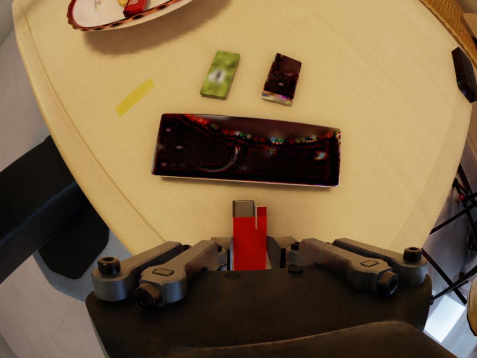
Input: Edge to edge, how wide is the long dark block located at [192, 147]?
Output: 5.0 cm
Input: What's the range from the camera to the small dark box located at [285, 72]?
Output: 16.5 cm
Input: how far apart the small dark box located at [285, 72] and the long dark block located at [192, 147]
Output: 10.6 cm
